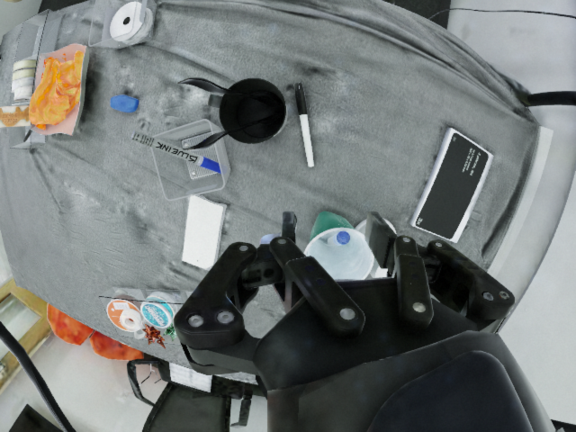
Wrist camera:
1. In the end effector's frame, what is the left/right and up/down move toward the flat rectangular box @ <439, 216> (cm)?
25.8 cm right, 9.6 cm down.
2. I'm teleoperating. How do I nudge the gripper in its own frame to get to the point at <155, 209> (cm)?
28.0 cm left, 9.6 cm down, 26.3 cm forward.
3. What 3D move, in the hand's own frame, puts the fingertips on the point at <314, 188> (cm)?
2.1 cm right, 5.6 cm down, 24.7 cm forward.
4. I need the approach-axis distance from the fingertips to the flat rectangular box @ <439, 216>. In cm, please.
21.4 cm.
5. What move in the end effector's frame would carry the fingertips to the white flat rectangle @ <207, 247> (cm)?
17.3 cm left, 16.4 cm down, 23.9 cm forward.
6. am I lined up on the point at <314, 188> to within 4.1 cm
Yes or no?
No.
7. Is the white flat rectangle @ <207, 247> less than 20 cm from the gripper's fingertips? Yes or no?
No.
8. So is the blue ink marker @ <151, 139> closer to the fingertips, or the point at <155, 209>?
The blue ink marker @ <151, 139>.
